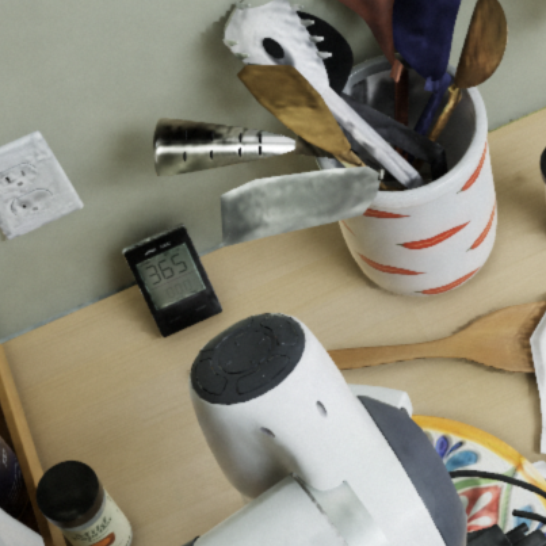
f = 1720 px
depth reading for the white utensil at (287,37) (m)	1.3
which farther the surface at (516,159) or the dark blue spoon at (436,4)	surface at (516,159)
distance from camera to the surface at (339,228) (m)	1.5
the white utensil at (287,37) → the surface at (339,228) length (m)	0.3
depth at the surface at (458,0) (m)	1.3
